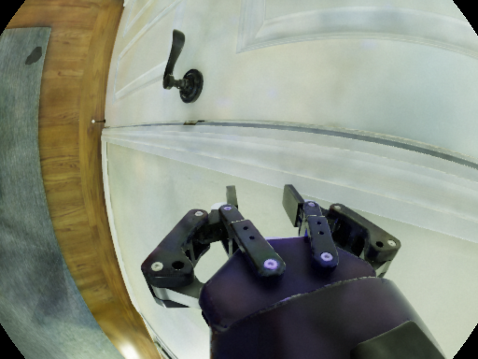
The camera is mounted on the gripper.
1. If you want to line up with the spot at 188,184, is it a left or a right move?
left
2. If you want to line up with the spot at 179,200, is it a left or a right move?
left
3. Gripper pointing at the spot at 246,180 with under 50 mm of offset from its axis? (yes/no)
yes
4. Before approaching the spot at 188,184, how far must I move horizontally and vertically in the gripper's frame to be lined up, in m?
0.101 m left; 0.059 m down
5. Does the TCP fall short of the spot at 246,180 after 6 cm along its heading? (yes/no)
yes
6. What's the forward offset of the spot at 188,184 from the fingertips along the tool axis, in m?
0.176 m
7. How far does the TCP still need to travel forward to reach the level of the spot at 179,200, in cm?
19.3 cm
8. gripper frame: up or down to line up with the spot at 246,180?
down
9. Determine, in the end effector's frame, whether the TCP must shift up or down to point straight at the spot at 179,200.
down
